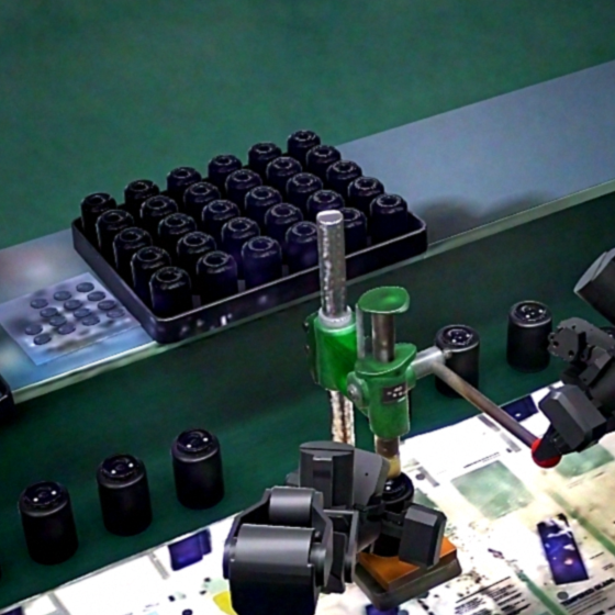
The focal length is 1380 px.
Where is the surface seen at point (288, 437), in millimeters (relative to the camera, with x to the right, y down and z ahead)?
(-26, 178, 1881)

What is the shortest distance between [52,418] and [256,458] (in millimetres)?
308

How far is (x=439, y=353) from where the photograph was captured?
5.124 ft

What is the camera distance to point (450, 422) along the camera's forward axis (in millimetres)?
1892

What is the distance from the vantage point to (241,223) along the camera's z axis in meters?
2.137

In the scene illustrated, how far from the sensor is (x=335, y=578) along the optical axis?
51.86 inches

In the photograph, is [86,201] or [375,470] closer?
[375,470]

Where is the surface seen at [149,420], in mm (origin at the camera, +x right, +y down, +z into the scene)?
(-220, 157, 1927)

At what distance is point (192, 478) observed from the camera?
5.698 feet

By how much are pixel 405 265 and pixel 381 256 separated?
0.235 ft

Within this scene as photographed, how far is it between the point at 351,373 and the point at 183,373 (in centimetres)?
54.2

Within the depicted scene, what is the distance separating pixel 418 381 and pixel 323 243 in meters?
0.519

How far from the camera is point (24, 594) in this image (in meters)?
1.660

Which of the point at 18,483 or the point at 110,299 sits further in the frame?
the point at 110,299

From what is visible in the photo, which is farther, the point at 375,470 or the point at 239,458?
the point at 239,458

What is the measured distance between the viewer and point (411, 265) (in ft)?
7.305

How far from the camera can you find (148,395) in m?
1.973
